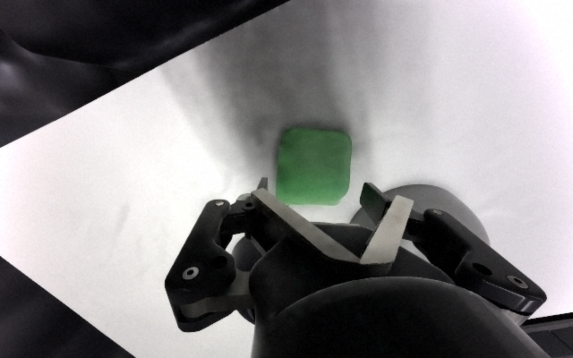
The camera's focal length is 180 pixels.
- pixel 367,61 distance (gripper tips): 13 centimeters.
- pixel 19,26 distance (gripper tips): 26 centimeters.
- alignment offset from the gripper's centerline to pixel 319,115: Right 1 centimeter / up 6 centimeters.
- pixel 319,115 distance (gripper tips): 8 centimeters.
